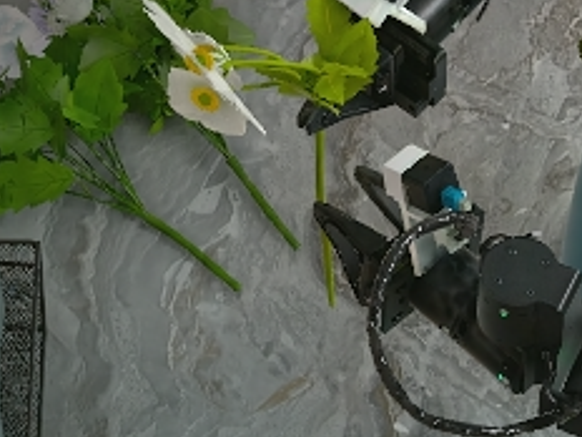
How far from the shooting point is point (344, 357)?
16.201 ft

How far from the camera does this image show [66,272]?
16.322 feet

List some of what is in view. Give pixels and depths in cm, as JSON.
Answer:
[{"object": "black wire basket", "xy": [31, 330], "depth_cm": 450.7}]

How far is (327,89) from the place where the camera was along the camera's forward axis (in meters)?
4.510

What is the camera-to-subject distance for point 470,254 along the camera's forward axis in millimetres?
4599

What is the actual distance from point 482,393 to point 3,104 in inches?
17.17

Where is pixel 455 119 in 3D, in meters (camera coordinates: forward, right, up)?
(5.053, 0.131, 0.079)

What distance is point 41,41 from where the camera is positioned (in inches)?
198.41

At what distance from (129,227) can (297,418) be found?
21.6cm

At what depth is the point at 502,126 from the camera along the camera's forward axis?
5049mm

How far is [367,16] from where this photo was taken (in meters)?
4.521

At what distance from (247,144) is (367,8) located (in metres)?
0.533

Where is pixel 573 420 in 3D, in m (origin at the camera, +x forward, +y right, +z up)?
(4.547, 0.202, -0.144)

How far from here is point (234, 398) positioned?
16.136 feet
